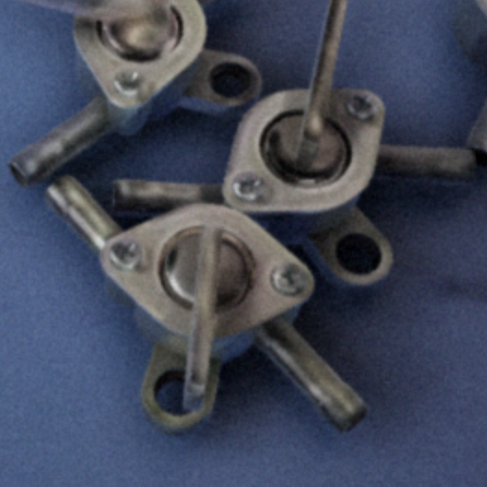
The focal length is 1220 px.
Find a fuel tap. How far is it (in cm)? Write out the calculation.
Position in the image: (224, 308)
Endpoints: (142, 333), (300, 261)
Apparent size = √((300 - 142)² + (333 - 261)²) = 174 px
True size ≈ 2.5 cm
Depth = focal length × true size / apparent size = 1220 × 2.5 / 174 = 17.5 cm
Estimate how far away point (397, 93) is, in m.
0.20
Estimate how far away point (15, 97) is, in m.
0.20
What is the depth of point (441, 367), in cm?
18.1
